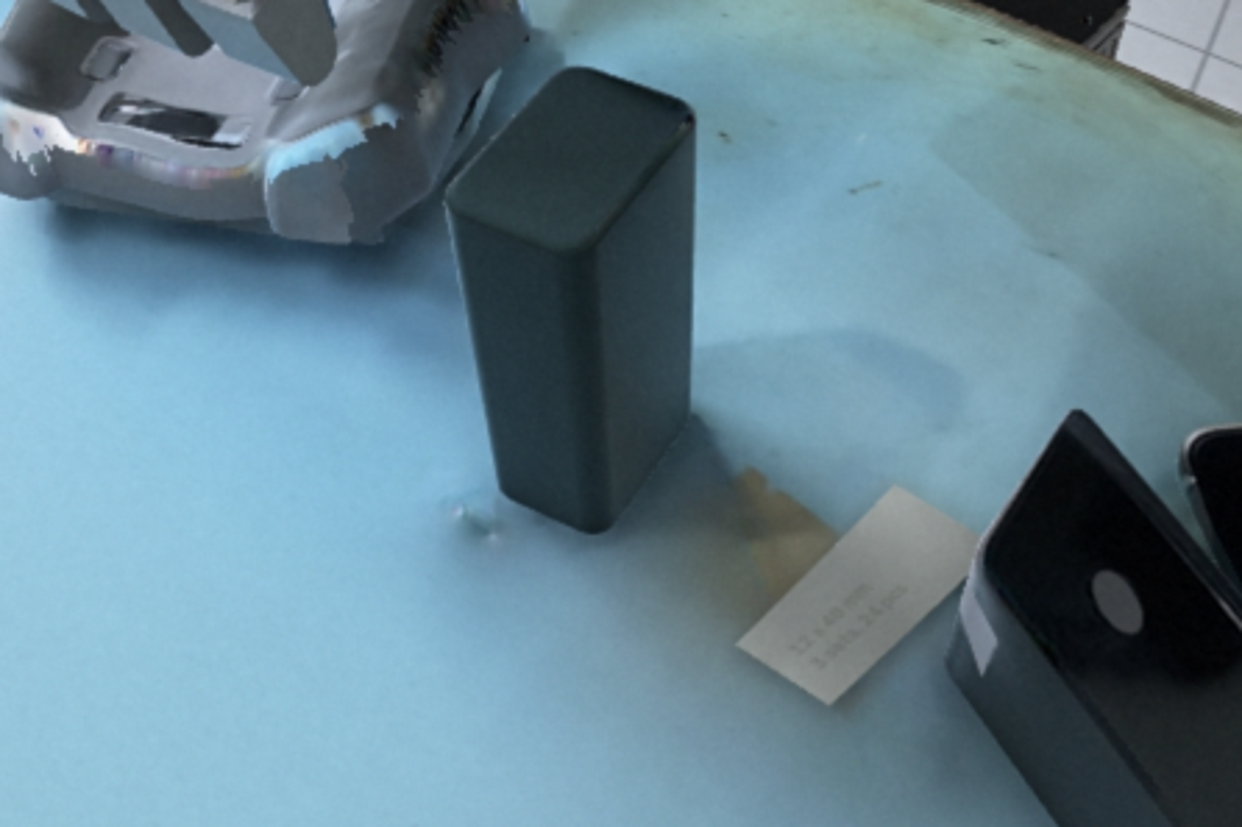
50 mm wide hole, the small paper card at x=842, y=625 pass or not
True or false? True.
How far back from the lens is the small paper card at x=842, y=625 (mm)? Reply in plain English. Seen from the camera, the small paper card at x=842, y=625 lies at a depth of 365 mm.
